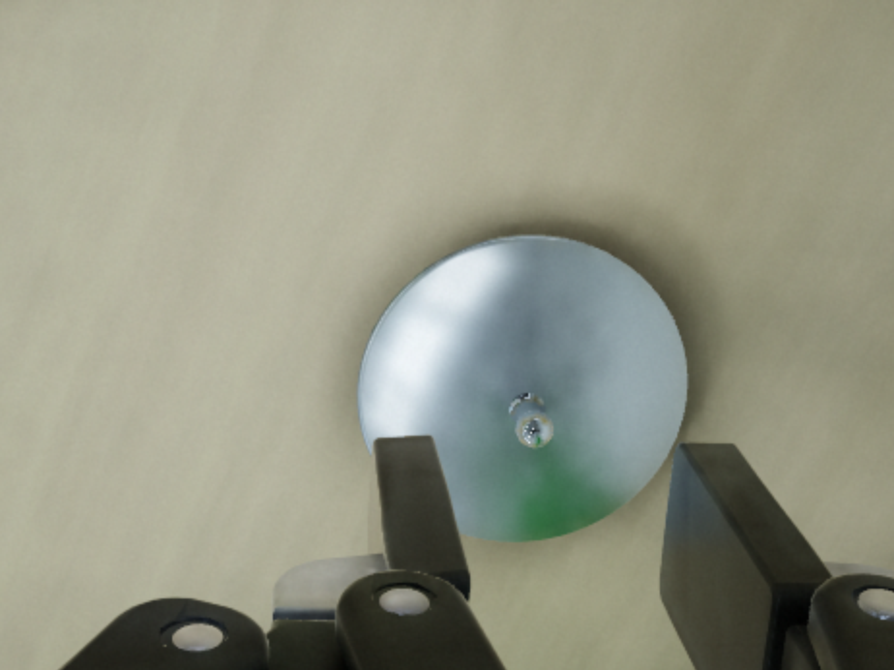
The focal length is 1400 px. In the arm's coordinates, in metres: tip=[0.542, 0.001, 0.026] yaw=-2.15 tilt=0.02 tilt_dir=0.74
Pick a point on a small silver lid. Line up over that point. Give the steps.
Small silver lid: pixel (554, 432)
Going straight down, the gripper lands at: (503, 390)
Offset right in the image ≈ 0.008 m
Offset up in the image ≈ -0.007 m
Image right, in the arm's axes = (cos(yaw), sin(yaw)) = (cos(-2.15), sin(-2.15)) = (-0.547, -0.837)
Image up, in the arm's axes = (-sin(yaw), cos(yaw)) = (0.837, -0.547)
Move = offset right · image right + offset up · image up = 0.008 · (-0.547, -0.837) + (-0.007) · (0.837, -0.547) = (-0.010, -0.003) m
Target = tip + move = (0.542, 0.001) + (-0.010, -0.003) = (0.532, -0.002) m
Length of the move = √((-0.010)² + (-0.003)²) = 0.010 m
Already lined up (within 0.02 m)? 0.010 < 0.02, so yes
